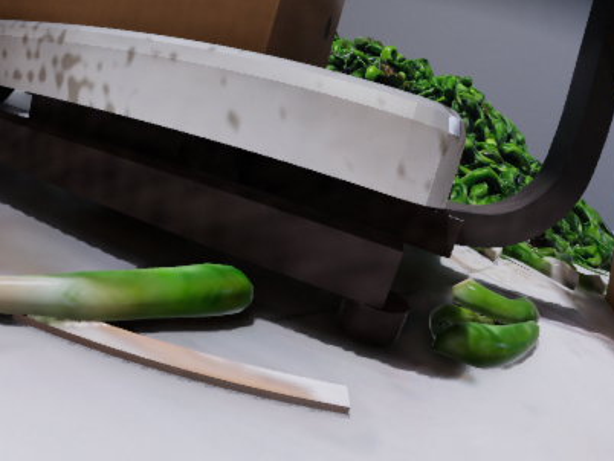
Prompt: Checking: how far is the green pepper at pixel (x=118, y=290) from my camera right now?
Response: 12.2 cm

Prompt: Checking: how far is the digital scale at pixel (x=269, y=176) from my camera right now?
Response: 28.0 cm

Prompt: Checking: how far is the spot at (x=324, y=260) from my camera right now?
Response: 16.2 cm

Prompt: Checking: how far is the spot at (x=364, y=130) from my camera right now?
Response: 13.7 cm

Prompt: Checking: how far is the spot at (x=145, y=69) from my camera right now?
Response: 14.9 cm

Prompt: Checking: how far is the spot at (x=373, y=165) from my camera right now?
Response: 13.8 cm

Prompt: Between the digital scale at pixel (x=269, y=176) and the spot at (x=342, y=277), what's the distance?
Response: 13.6 cm

